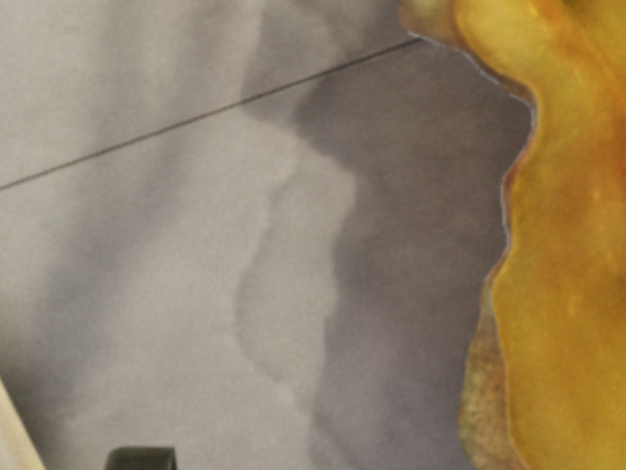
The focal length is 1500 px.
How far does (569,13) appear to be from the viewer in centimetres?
22.9

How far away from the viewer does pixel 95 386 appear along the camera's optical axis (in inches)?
10.99

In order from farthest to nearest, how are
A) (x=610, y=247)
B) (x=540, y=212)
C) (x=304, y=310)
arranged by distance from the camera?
(x=304, y=310)
(x=610, y=247)
(x=540, y=212)

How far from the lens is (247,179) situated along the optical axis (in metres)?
0.274

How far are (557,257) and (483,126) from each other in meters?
0.044

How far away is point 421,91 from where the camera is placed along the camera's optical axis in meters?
0.275

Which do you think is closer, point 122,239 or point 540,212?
point 540,212

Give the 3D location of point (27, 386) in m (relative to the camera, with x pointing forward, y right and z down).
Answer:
(0.277, -0.052, 0.028)

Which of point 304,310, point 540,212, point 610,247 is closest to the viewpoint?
point 540,212

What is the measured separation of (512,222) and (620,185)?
0.033 meters

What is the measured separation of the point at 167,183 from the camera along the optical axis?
27.1 cm

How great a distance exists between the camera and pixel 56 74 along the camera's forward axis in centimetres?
26.2

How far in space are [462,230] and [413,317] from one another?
0.019 m

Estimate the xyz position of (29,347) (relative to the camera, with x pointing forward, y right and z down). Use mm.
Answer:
(275, -51, 20)

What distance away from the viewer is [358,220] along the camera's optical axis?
11.02 inches

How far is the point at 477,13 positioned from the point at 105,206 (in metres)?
0.084

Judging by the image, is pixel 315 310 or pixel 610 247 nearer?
pixel 610 247

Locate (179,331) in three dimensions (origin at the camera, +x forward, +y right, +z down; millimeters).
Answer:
(279, -25, 18)

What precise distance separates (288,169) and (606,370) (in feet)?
0.221

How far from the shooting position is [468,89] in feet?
0.908

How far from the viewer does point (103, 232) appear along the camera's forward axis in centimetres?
27.1

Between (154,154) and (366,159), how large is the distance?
3.9 cm
